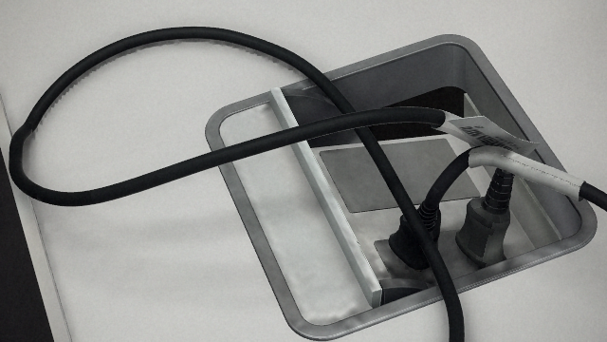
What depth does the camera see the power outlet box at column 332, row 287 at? I'd say 0.584 metres.
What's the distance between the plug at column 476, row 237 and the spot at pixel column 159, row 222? Around 0.160 metres, point to point.
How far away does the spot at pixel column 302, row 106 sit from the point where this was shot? 0.669 metres, roughly.
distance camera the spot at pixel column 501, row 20 0.695 metres, roughly.
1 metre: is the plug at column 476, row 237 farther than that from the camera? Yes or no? No.
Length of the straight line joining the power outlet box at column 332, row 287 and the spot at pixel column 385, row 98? Roughly 0.153 metres.
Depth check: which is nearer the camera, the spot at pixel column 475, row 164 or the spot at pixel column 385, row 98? The spot at pixel column 475, row 164 is closest.
